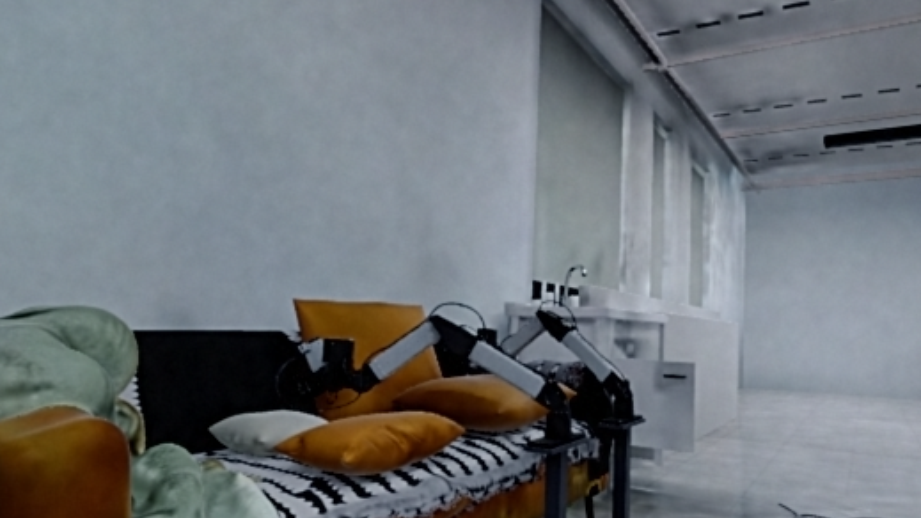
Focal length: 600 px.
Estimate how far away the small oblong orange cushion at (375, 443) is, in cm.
130.1
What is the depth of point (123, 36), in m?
1.43
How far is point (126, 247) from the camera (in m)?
1.43
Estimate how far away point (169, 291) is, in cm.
151.9
